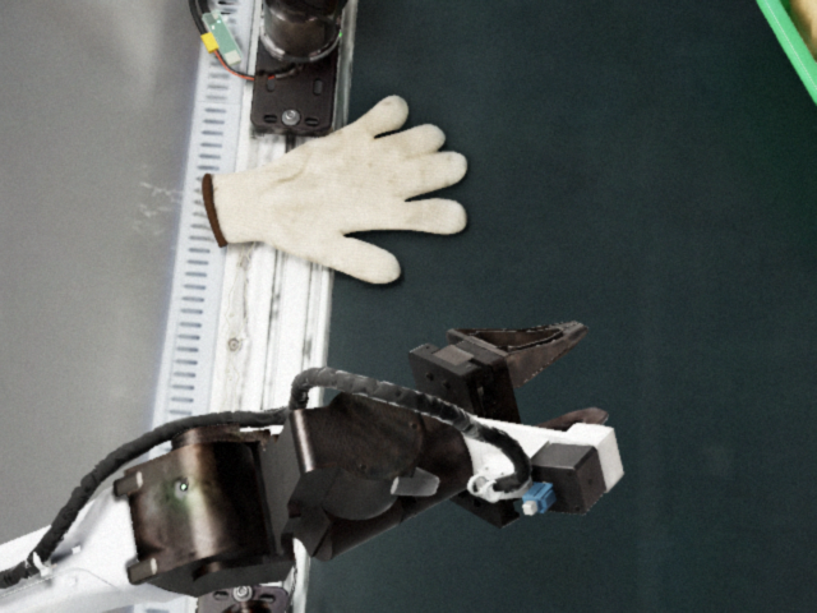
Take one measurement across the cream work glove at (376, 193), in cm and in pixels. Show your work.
Physical size ~ 18.8 cm
Edge pixels: (264, 241), (464, 157)
Size in the image = sqrt((464 - 264)**2 + (241 - 157)**2) = 217 px
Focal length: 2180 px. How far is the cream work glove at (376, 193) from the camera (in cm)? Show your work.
Depth = focal length * physical size / size in the image = 2180 * 18.8 / 217 = 188.9 cm
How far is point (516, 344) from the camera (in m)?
1.30
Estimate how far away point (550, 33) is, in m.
1.92
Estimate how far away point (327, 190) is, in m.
1.83
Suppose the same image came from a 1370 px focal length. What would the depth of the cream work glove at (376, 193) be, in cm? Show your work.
Depth = focal length * physical size / size in the image = 1370 * 18.8 / 217 = 118.7 cm
